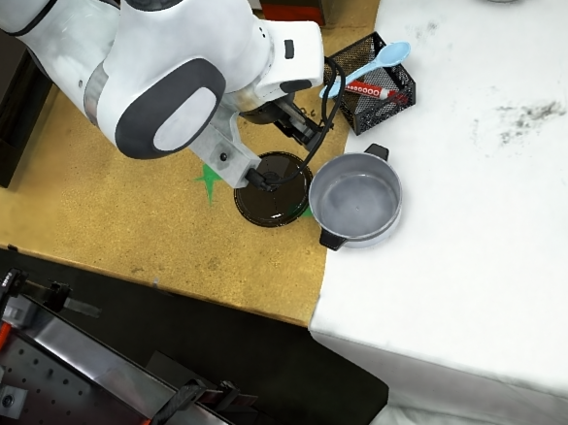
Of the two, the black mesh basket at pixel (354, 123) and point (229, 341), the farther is point (229, 341).
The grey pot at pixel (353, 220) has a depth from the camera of 77 cm.
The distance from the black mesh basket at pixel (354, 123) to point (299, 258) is 21 cm.
